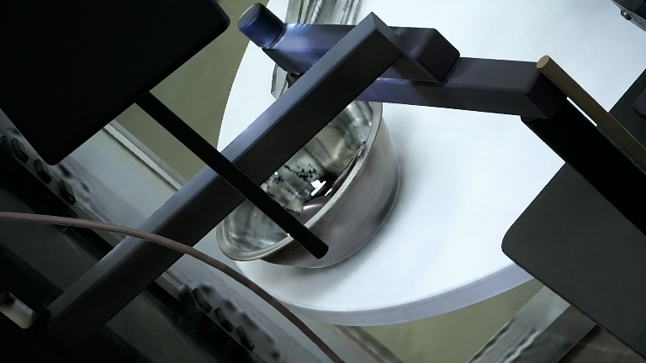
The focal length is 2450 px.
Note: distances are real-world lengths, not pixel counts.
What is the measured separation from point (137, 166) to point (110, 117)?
153.0cm

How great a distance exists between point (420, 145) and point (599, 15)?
205mm

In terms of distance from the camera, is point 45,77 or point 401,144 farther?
point 401,144

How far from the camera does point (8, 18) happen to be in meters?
1.351

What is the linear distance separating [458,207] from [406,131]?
168mm

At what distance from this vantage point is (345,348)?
3.050 m

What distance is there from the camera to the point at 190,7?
4.338 feet

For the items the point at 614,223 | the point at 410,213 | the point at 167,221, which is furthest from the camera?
the point at 410,213

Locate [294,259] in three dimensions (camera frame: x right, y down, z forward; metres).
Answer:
(-0.025, 0.068, 2.137)

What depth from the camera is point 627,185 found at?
1.358 metres

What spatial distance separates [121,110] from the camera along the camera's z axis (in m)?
1.355

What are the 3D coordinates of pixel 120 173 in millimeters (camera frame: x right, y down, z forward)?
(-238, -9, 2882)

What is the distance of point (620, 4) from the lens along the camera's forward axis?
5.829 feet

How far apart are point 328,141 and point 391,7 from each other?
0.222 metres

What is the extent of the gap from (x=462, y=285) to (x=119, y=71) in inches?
28.15

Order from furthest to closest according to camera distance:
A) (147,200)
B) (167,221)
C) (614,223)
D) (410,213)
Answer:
1. (147,200)
2. (410,213)
3. (614,223)
4. (167,221)

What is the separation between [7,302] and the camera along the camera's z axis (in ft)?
4.715

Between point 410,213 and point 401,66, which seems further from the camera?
point 410,213

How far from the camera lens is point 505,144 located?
6.876 feet

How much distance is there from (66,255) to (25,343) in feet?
0.511

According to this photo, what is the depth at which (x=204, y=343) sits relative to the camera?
9.274 feet

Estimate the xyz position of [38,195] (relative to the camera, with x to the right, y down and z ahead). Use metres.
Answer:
(-0.314, 0.015, 2.709)

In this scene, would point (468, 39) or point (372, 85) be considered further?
point (468, 39)
